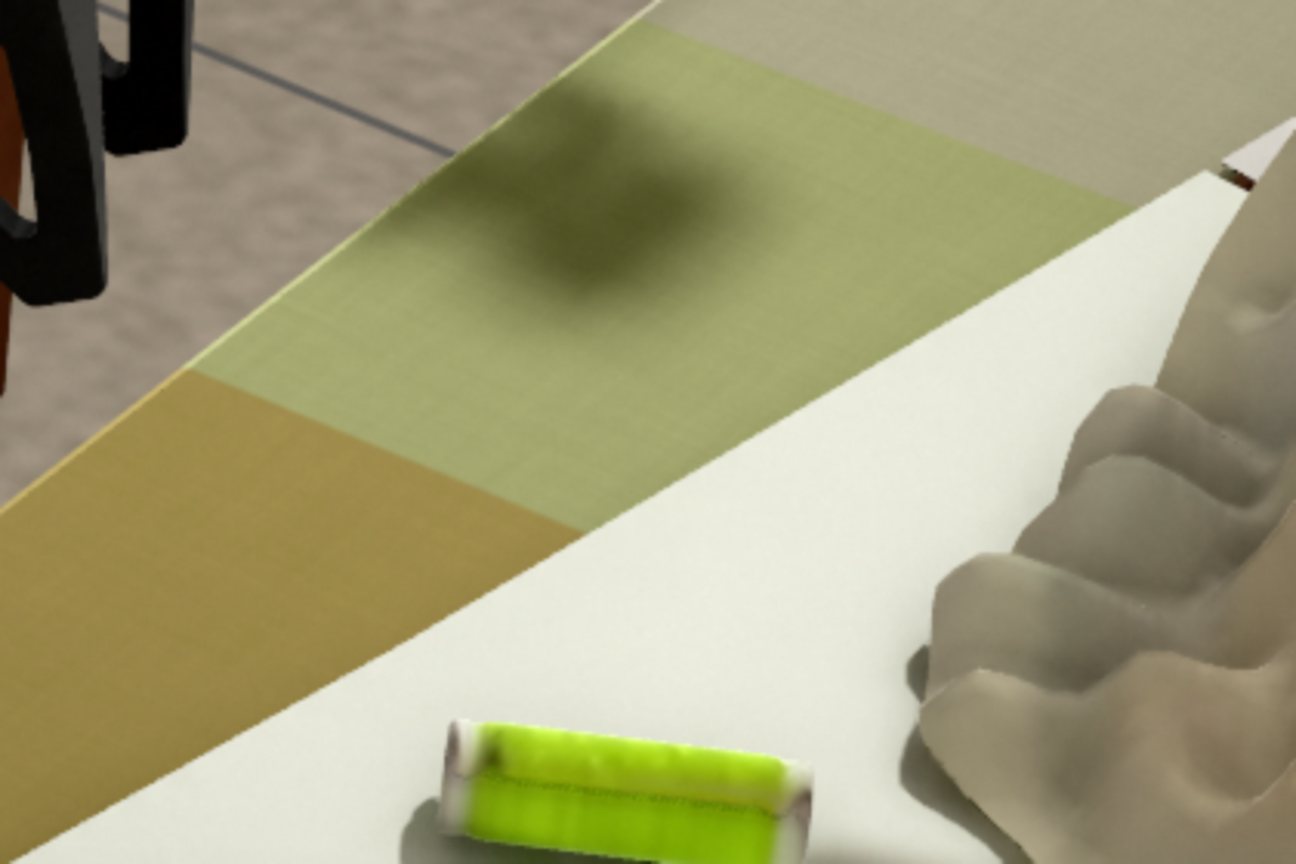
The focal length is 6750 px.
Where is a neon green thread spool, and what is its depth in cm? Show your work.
Location: (556, 772)
Edges: (441, 775), (810, 820)
Apparent size = √((810 − 441)² + (820 − 775)²) = 372 px
Real size ≈ 6.5 cm
Distance = focal length × real size ÷ apparent size = 6750 × 6.5 ÷ 372 = 117.9 cm
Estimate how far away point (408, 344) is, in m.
1.34
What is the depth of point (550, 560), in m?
1.28
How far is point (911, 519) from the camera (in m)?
1.30
